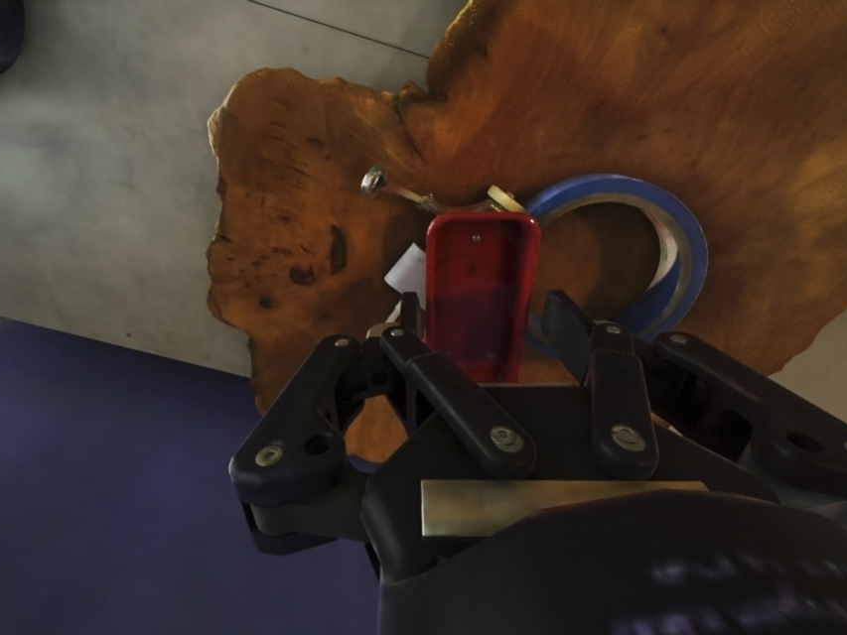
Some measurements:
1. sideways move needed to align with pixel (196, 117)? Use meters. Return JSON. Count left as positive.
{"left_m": 0.146}
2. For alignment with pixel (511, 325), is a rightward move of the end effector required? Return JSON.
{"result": true}
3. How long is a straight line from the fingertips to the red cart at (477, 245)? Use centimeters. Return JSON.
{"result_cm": 2.8}
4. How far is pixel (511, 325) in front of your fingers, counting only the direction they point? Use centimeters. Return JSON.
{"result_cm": 0.6}
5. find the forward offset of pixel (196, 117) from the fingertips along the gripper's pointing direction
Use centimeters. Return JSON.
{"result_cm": 5.8}
